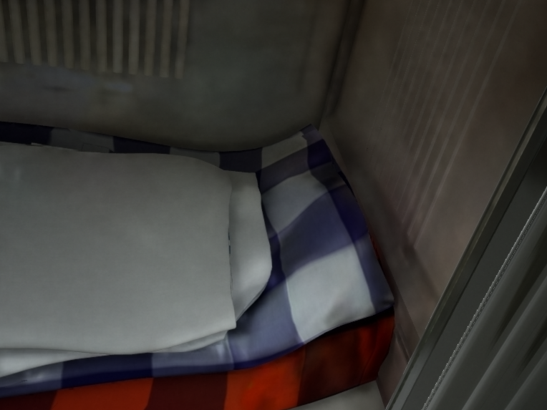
The spot at x=277, y=79 appears at a camera distance of 43 cm.
The spot at x=374, y=261 lies at roughly 30 cm from the camera.
Between the spot at x=157, y=49 and the spot at x=339, y=290, the one that comes first in depth is the spot at x=339, y=290.
In the depth comparison of the spot at x=286, y=18 and the spot at x=76, y=237, the closer one is the spot at x=76, y=237.
Between the spot at x=286, y=18 and the spot at x=339, y=290, the distance is 22 cm.
